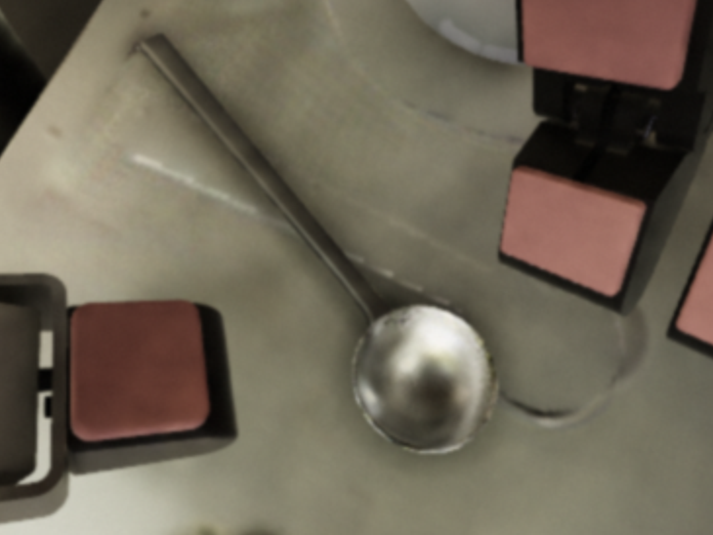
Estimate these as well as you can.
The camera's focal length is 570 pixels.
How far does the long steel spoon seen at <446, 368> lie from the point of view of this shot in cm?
16.3
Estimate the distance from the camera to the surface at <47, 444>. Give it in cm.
14.9
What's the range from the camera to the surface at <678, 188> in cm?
10.5
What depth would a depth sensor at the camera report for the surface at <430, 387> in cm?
16.2
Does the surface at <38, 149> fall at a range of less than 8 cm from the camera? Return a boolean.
false
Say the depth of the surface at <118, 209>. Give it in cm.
17.3
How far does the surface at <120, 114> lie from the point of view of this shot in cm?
18.4
